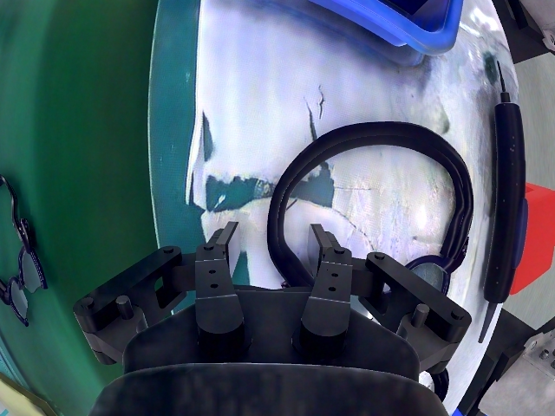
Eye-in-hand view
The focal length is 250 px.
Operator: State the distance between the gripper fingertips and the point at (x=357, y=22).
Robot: Distance from the claw tips to the point at (x=357, y=22) is estimated at 166 mm.
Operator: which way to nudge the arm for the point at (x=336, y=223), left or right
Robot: Compared with the jaws, the point at (x=336, y=223) is off to the right.
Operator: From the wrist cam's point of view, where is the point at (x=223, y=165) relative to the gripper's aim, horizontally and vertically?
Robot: Relative to where the gripper currently aims, the point at (x=223, y=165) lies 34 mm to the left and 44 mm up.
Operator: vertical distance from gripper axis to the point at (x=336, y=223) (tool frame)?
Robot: In the gripper frame, the vertical correction needed to align with the point at (x=336, y=223) is 5 mm up.
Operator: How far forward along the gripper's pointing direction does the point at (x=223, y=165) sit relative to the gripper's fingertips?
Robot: Projected onto the approach axis, the distance from the fingertips to the point at (x=223, y=165) comes to 20 mm.
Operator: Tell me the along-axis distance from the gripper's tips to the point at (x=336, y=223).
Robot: Measured along the approach axis, the fingertips are short of the point at (x=336, y=223) by 17 mm.
